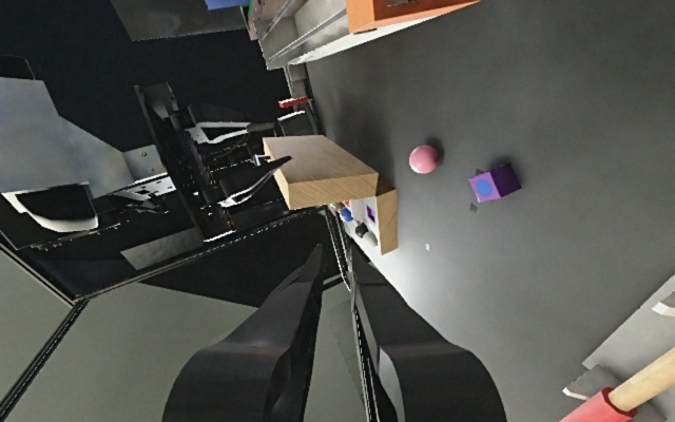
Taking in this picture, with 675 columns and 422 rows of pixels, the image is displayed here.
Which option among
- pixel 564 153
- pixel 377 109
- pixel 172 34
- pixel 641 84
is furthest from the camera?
pixel 172 34

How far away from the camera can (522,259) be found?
7.92 inches

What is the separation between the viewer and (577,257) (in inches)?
6.34

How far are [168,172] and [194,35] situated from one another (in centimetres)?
64.9

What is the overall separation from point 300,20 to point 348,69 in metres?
0.16

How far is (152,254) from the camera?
2.595ft

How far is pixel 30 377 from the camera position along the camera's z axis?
53.8cm

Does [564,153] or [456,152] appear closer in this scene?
[564,153]

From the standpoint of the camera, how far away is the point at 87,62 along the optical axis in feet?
1.87

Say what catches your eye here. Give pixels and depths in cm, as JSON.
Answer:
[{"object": "pink ball", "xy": [427, 155], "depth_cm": 23.6}, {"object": "case", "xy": [322, 173], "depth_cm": 31.8}, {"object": "chalk", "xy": [493, 184], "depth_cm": 17.6}]

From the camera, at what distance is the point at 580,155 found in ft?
0.46

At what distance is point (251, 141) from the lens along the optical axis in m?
0.60

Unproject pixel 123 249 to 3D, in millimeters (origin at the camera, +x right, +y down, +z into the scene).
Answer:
(-709, 128, 765)

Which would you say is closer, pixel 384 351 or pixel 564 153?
pixel 384 351

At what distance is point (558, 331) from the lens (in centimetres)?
19.5

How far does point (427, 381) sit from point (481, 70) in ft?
0.70

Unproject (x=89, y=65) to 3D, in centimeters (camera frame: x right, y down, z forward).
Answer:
(-61.8, -36.1, 57.3)

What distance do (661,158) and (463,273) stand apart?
200 mm
